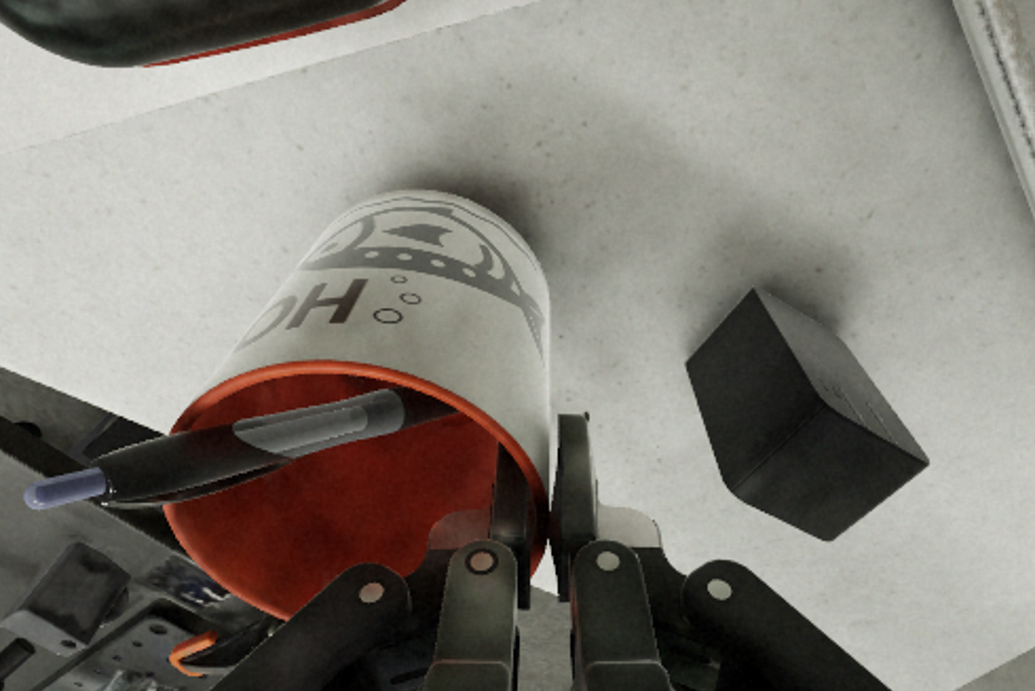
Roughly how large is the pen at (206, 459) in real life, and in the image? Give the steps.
True size ~ 7.8 cm
Edge pixels: (29, 504), (403, 411)
Size in pixels = sqrt((403 - 29)**2 + (504 - 411)**2) = 385 px
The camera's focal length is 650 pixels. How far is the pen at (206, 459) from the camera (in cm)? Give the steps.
Distance from the camera = focal length * true size / size in pixels = 650 * 7.8 / 385 = 13.2 cm
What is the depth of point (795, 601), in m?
0.344
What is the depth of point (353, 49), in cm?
11.3
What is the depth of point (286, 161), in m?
0.215
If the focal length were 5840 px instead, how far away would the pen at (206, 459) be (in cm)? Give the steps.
Distance from the camera = focal length * true size / size in pixels = 5840 * 7.8 / 385 = 118.3 cm
